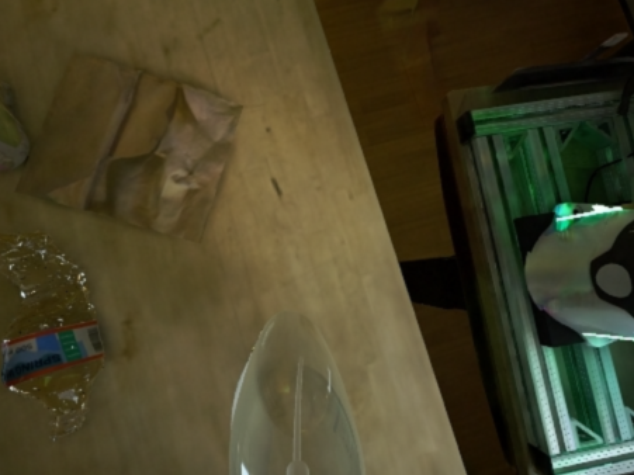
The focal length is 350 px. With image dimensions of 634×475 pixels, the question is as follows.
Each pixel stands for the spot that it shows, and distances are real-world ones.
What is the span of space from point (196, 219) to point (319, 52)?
0.239 meters

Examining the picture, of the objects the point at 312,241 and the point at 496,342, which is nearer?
the point at 312,241

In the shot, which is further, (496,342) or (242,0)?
(496,342)

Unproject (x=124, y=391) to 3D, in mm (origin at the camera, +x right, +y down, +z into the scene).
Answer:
(-196, 156, 341)

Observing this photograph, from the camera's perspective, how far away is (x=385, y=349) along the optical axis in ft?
1.239

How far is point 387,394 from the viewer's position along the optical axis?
1.221ft

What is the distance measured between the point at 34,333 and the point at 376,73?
1392 millimetres

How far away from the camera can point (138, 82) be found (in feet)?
1.225

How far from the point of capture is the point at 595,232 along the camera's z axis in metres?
0.411

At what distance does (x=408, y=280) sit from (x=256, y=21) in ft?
2.168

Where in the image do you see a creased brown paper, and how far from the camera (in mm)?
(139, 118), 371 mm

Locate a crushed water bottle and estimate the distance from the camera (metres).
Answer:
[47, 361], 0.292 metres

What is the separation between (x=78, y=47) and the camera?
0.377m

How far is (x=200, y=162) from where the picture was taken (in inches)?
14.83

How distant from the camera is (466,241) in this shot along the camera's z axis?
57.1cm

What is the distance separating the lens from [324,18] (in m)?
1.390

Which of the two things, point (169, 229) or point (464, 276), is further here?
point (464, 276)

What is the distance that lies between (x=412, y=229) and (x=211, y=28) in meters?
1.065

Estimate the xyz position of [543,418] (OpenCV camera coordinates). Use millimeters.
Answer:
(288, 233, 472)
